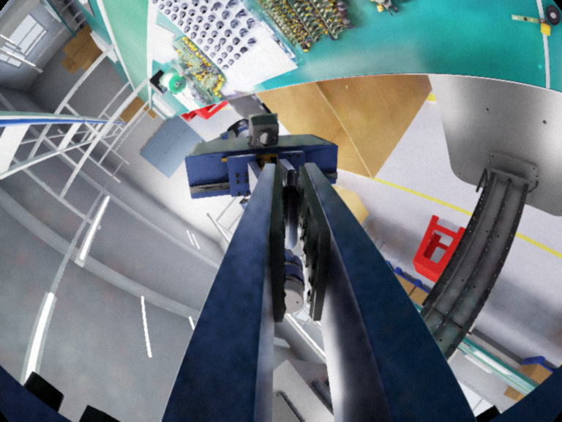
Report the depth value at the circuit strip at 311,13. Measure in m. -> Roughly 0.233 m from the viewpoint.
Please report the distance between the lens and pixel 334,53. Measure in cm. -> It's 29.6 cm away.
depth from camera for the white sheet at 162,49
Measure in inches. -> 28.2 in from the camera.
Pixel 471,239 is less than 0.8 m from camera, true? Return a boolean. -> True
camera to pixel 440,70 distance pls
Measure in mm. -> Its depth is about 197 mm.
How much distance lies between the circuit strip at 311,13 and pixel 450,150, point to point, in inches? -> They're about 28.4 in apart.
